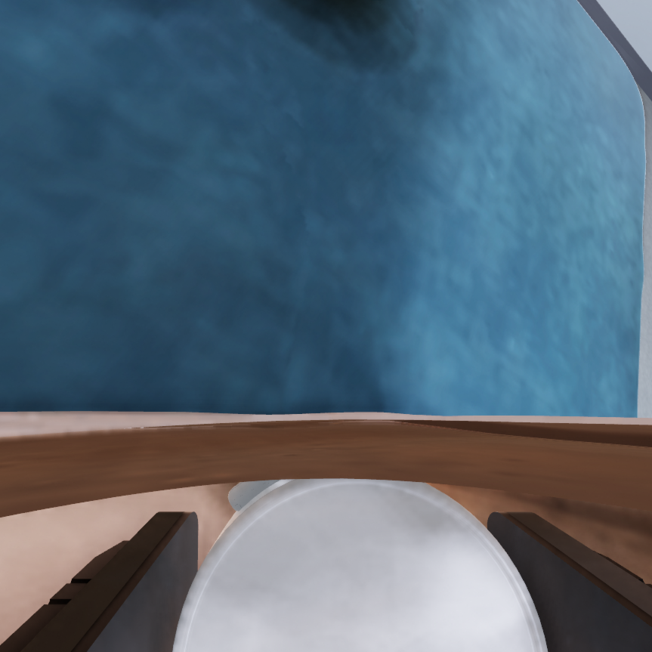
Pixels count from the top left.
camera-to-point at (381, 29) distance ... 0.18 m
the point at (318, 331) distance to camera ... 0.12 m
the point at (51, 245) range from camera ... 0.09 m
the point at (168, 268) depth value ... 0.10 m
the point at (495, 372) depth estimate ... 0.17 m
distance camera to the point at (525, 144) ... 0.23 m
